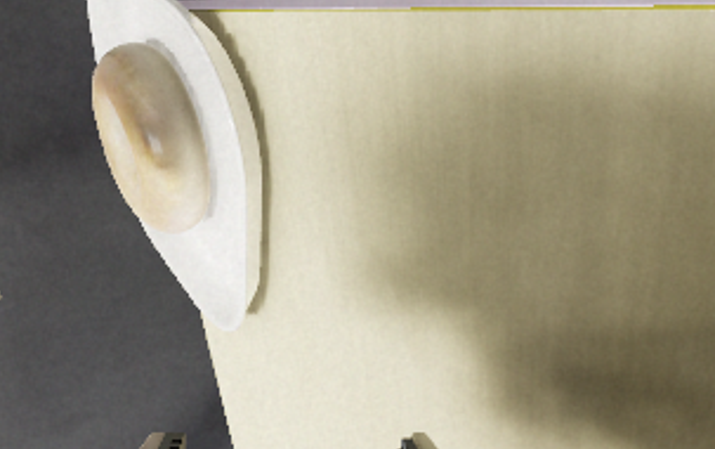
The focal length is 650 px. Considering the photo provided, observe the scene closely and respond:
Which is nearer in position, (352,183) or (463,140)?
(463,140)

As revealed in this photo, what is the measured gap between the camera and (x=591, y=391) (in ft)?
0.465

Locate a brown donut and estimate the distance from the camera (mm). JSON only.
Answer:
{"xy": [140, 102], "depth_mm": 243}

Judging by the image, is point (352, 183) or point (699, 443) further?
point (352, 183)

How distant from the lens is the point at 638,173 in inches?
4.63

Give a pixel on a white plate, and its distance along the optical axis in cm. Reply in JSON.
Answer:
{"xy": [187, 43], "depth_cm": 24.4}

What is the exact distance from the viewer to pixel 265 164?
9.13 inches

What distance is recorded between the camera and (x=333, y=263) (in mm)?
215

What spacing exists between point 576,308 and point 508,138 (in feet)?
0.122

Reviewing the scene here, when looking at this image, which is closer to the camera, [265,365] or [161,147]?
[161,147]

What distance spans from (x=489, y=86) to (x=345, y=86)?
0.051 m

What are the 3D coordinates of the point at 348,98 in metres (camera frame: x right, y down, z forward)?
(-0.003, -0.034, 0.179)

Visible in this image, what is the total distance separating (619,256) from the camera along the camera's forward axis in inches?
4.95

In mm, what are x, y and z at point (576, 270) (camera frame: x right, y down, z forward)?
(43, 9, 135)

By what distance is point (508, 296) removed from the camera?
153mm

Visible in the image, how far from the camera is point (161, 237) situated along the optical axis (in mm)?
335

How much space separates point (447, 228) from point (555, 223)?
3.2 cm

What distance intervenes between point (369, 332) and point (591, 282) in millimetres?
91

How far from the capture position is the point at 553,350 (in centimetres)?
14.7
